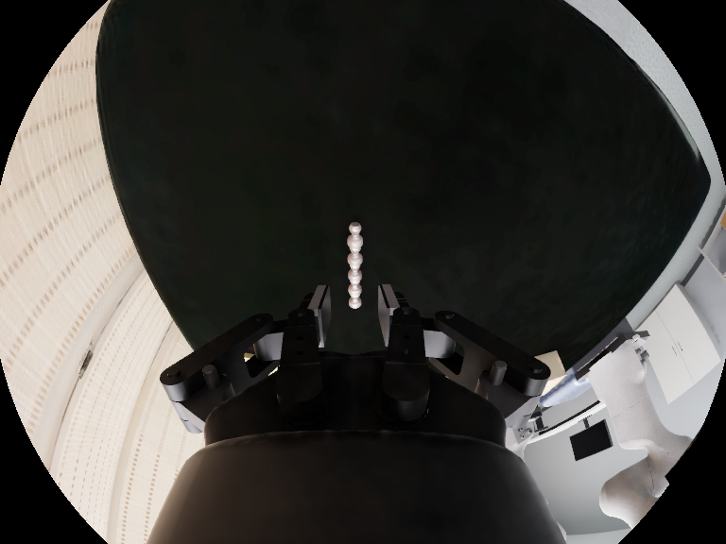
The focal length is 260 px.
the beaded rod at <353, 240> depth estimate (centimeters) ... 16.8
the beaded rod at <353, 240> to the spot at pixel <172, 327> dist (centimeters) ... 92.8
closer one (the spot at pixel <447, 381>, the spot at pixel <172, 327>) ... spot at pixel <447, 381>
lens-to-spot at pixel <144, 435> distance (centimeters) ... 46.9
